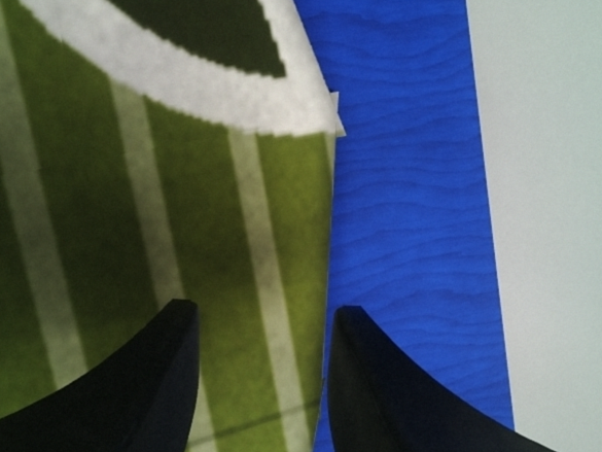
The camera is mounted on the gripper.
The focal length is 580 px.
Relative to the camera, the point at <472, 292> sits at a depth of 17 centimetres.
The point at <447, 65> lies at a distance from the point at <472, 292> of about 7 centimetres.
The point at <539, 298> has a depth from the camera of 27 centimetres.
